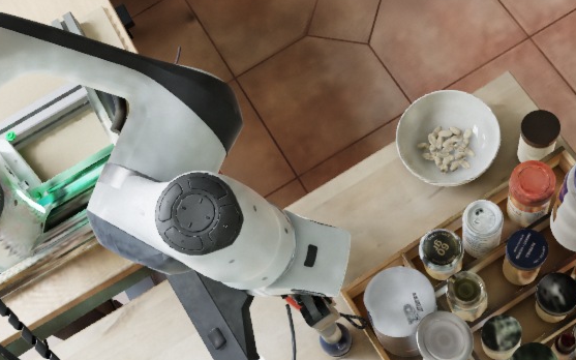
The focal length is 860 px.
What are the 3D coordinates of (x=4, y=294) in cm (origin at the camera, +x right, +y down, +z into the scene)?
(-43.7, 17.6, 133.5)

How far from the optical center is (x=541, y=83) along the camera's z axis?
222.2 cm

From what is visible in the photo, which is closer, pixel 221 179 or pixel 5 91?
pixel 221 179

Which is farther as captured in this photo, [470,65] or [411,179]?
[470,65]

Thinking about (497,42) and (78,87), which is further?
(497,42)

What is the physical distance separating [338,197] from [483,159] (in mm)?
212

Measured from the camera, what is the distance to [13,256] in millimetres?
1299

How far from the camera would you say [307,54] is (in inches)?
93.93

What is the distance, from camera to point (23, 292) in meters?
1.34

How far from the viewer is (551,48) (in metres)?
2.25

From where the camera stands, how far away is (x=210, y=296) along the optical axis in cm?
85.5

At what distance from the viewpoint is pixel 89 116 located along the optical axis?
56.30 inches

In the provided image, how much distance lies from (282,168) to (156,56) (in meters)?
0.53

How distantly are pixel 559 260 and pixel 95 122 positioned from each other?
0.76 m

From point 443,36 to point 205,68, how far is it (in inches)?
26.11

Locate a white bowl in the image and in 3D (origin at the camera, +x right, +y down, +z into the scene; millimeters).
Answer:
(453,111), at (238, -99, 1240)

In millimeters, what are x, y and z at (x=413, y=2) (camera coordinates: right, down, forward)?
(345, -489, 2381)

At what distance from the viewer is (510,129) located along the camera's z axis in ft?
4.05
